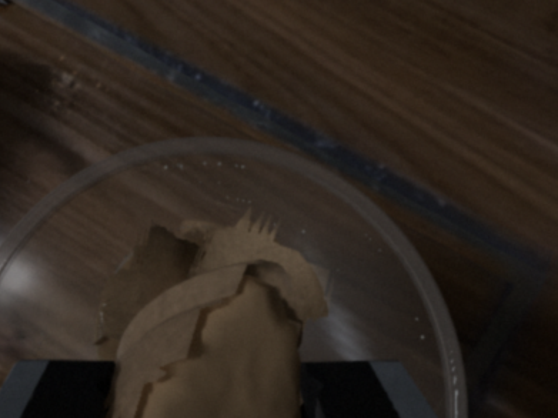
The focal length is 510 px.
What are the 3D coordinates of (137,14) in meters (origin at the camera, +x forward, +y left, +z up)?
(0.350, 0.104, 0.143)

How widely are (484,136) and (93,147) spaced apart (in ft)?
0.901

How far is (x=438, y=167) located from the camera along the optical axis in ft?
1.226

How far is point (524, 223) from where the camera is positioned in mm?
379

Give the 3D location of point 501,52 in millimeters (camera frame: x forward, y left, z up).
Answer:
(392, -158, 115)

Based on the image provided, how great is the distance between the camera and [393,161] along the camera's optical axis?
1.210ft

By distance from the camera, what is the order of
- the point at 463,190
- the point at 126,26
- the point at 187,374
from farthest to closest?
the point at 463,190, the point at 126,26, the point at 187,374

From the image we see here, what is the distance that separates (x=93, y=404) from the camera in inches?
2.57

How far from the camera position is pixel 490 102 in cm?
38.6

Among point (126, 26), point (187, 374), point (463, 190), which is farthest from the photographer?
point (463, 190)

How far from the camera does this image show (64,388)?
0.067 metres

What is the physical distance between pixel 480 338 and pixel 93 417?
34.2 centimetres

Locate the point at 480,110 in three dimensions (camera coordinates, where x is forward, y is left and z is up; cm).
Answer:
(38.4, -13.9, 7.1)

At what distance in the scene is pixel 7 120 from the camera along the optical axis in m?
0.326

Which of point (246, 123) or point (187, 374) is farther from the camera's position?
point (246, 123)

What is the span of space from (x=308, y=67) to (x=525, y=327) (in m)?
0.225

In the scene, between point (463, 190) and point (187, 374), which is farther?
point (463, 190)

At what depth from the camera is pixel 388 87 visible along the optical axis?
14.75 inches

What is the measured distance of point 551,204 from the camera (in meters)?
0.384

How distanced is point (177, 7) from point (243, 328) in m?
0.334

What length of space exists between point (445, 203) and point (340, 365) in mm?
311
